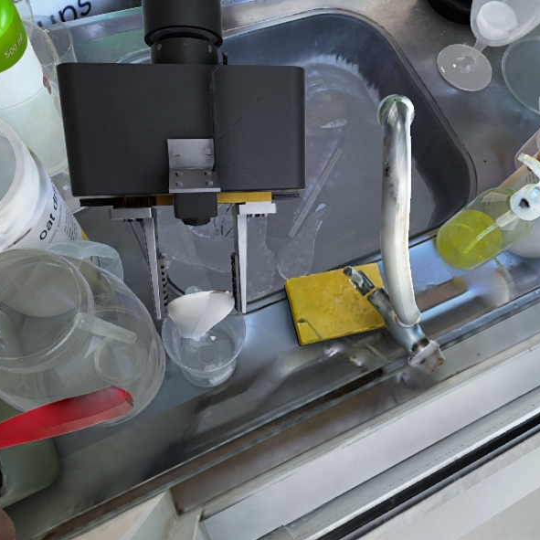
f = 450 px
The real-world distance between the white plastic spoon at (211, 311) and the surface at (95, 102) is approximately 14.2 cm.
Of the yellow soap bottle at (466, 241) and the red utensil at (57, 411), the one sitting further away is the yellow soap bottle.
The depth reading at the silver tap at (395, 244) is 26.9 cm.
